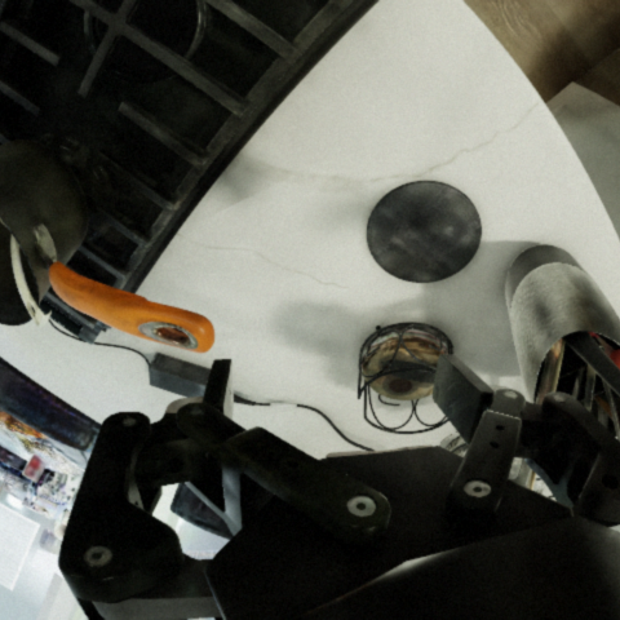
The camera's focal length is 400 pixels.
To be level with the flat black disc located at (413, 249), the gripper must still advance 0.204m.
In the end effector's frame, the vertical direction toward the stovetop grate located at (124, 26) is up.
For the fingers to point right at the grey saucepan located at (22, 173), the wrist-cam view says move up.
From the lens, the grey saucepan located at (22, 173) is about 0.288m away.
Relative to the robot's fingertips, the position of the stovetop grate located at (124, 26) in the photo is higher.
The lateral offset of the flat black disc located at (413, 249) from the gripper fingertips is 0.118m right.
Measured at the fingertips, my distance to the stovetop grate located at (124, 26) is 0.292m.
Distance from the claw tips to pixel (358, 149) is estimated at 0.222m.
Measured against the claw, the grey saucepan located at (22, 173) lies left.
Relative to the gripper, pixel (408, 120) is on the right.
